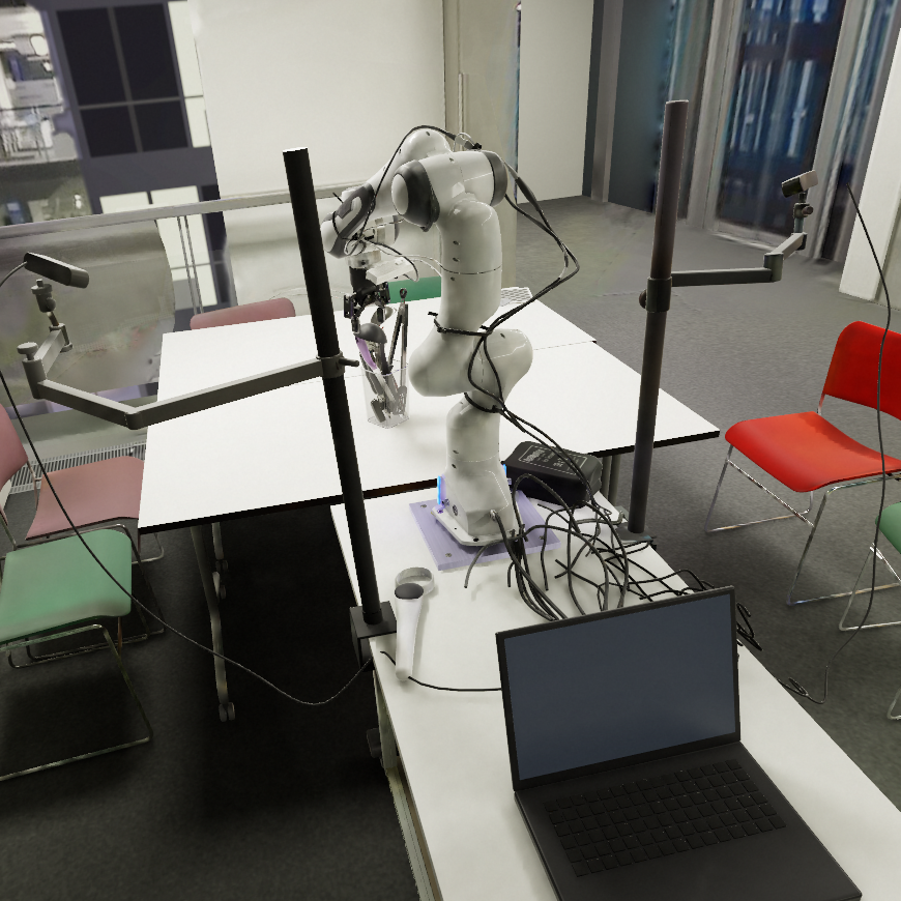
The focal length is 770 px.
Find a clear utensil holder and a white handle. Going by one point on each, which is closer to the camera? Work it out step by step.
Clear utensil holder: pixel (377, 393), depth ≈ 212.2 cm
White handle: pixel (413, 600), depth ≈ 142.2 cm
Comparison: 142.2 < 212.2
Closer: white handle
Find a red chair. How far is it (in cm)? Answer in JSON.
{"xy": [807, 435], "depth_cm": 255.3}
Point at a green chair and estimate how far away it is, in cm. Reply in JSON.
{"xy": [65, 569], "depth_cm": 219.7}
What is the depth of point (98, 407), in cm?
107.3
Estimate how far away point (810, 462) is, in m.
2.39
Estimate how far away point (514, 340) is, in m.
1.48
